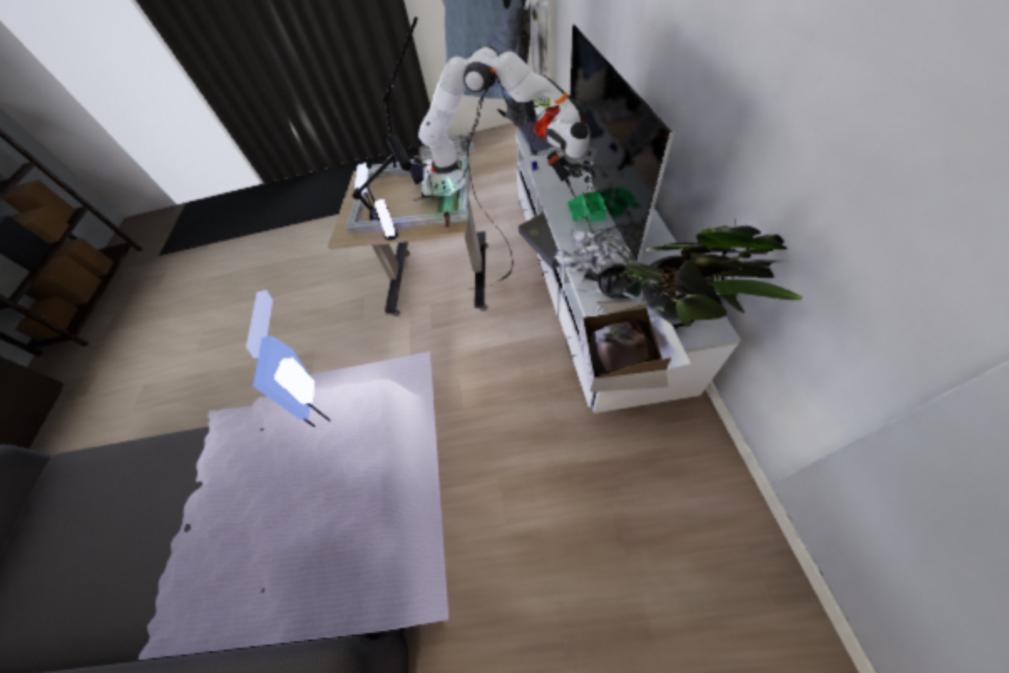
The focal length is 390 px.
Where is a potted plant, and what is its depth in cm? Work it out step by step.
Location: (696, 282)
Edge pixels: (698, 233), (718, 317)
Size in the image = √((718 - 698)² + (317 - 233)²) = 86 px
Physical size ≈ 25.0 cm
Depth = focal length · physical size / size in the image = 390 · 25.0 / 86 = 113.4 cm
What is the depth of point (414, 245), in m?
2.86
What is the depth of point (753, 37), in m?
1.16
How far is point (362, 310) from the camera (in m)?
2.58
